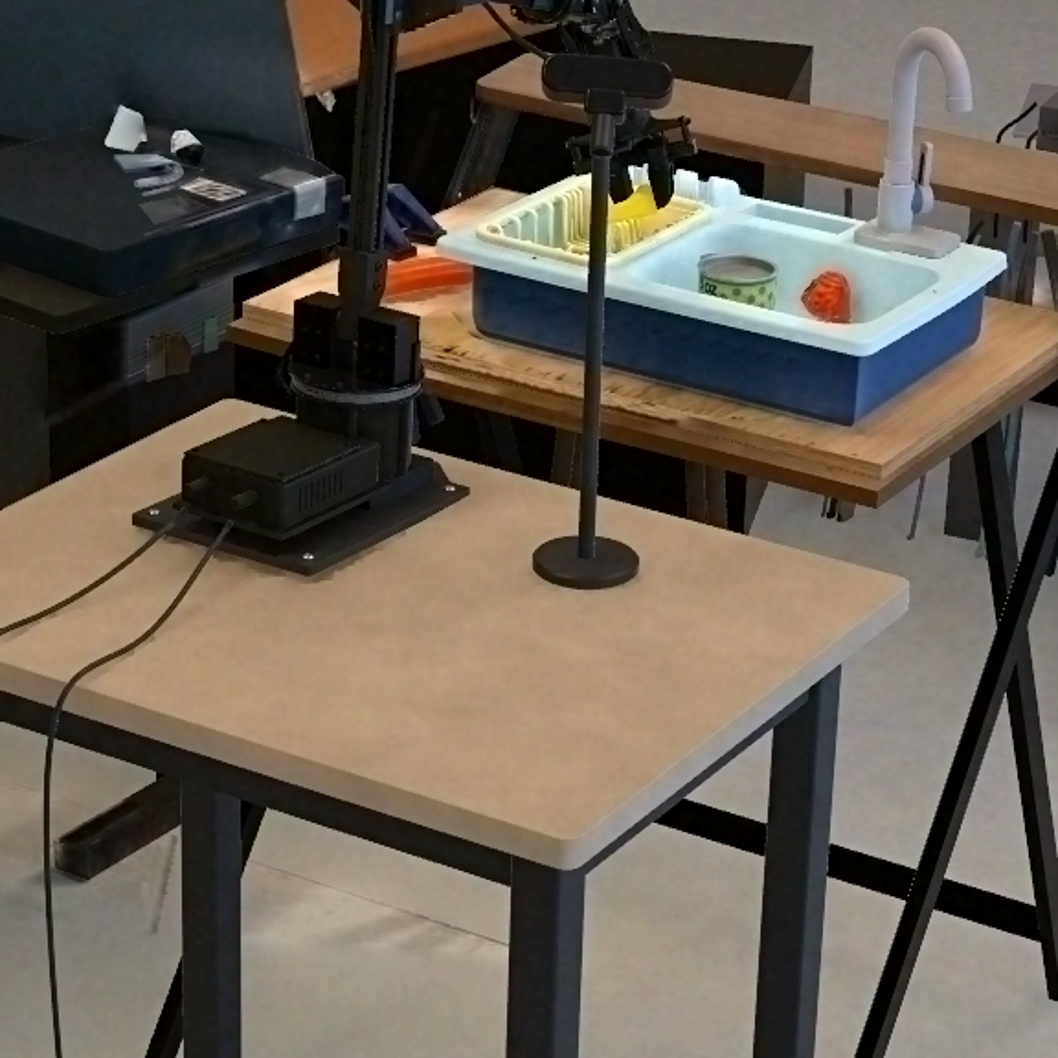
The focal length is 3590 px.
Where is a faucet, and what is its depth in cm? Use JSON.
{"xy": [915, 241], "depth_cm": 288.8}
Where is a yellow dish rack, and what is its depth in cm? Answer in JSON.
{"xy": [583, 186], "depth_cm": 298.3}
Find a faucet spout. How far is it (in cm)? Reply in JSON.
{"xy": [902, 197], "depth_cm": 289.2}
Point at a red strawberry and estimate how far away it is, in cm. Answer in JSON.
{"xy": [831, 307], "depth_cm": 286.6}
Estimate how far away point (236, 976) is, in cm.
291.4
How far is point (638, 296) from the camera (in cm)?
277.5
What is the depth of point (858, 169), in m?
3.047
